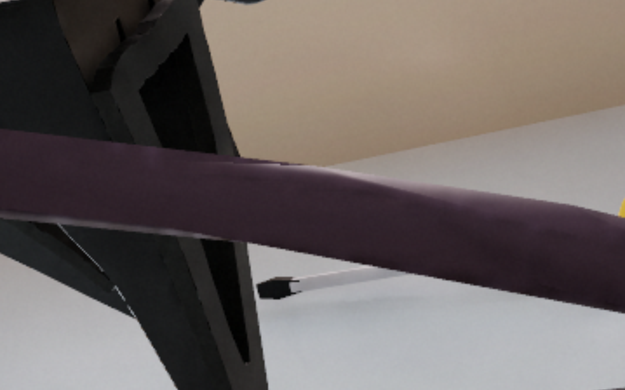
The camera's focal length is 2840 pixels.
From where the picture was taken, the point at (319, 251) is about 0.169 metres away.
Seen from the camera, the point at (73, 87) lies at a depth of 0.349 metres.
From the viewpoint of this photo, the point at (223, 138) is 0.400 metres away.
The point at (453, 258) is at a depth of 0.166 metres.
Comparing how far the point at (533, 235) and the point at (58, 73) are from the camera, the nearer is the point at (533, 235).
